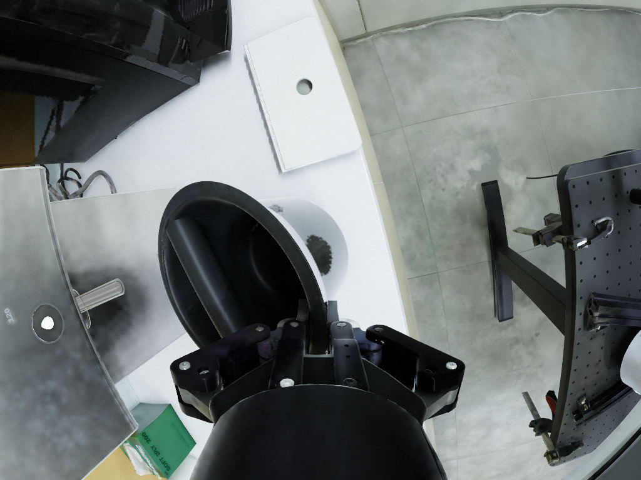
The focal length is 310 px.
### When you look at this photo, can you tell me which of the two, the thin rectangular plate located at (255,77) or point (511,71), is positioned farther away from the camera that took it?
Point (511,71)

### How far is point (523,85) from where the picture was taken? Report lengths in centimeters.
~93.6 cm

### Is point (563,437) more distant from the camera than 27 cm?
Yes

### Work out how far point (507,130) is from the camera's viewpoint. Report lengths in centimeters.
~99.4 cm

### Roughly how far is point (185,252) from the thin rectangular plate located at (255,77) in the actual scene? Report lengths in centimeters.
~22.6 cm

